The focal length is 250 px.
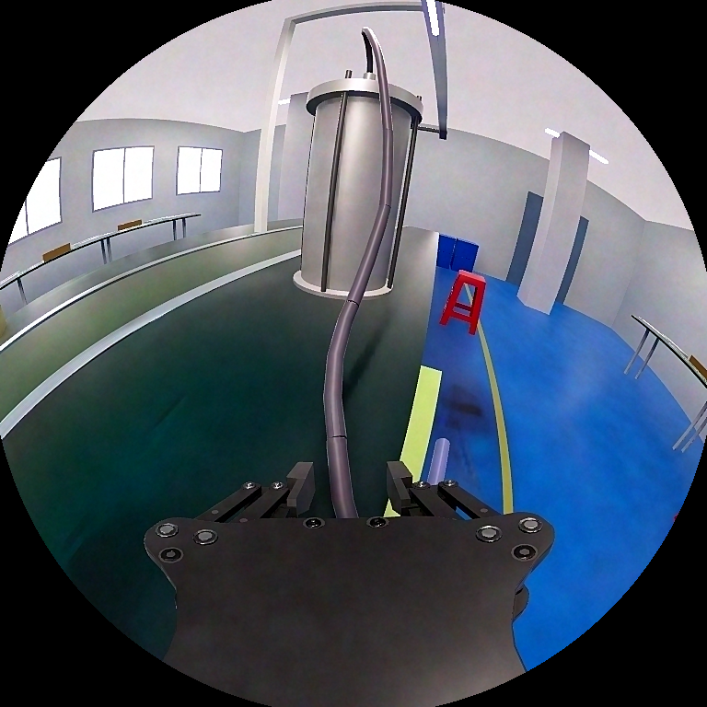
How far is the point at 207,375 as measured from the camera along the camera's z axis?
184 millimetres

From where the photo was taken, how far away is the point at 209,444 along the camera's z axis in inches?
5.21

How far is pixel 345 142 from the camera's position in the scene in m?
0.235

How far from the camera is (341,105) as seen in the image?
0.652 ft

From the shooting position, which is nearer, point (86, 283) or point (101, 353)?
point (101, 353)

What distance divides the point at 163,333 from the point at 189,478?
191 mm

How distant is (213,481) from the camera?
11.2cm

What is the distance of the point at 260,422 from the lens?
15.5 centimetres

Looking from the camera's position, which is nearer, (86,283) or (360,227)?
(360,227)

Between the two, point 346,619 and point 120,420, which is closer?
point 346,619

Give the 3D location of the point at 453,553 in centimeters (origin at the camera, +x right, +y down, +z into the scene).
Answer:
(1.9, 3.8, 3.4)

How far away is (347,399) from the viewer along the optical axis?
0.184 m

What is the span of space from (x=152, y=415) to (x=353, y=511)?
155mm

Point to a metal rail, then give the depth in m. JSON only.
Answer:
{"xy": [78, 363], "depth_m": 0.154}

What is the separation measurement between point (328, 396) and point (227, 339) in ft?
0.515

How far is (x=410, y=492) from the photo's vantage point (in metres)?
0.075

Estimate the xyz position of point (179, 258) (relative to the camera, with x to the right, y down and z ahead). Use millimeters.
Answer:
(-473, -258, 528)

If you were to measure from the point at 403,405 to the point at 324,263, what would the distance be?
224mm
